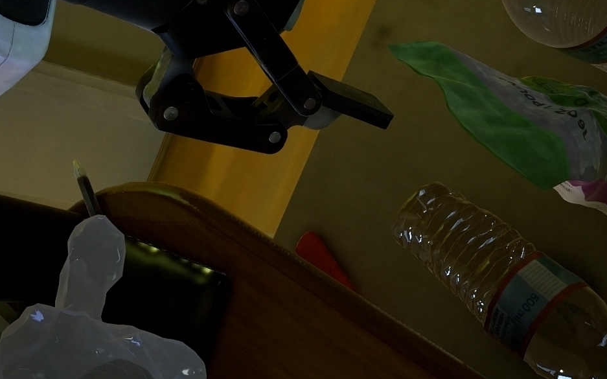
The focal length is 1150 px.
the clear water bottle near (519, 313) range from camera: 687 mm
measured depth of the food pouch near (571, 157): 548 mm
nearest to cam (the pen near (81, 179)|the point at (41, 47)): the point at (41, 47)
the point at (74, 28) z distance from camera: 2083 mm
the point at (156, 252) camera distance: 747 mm
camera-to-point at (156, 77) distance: 444 mm
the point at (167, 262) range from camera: 735 mm
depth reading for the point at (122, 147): 2271 mm
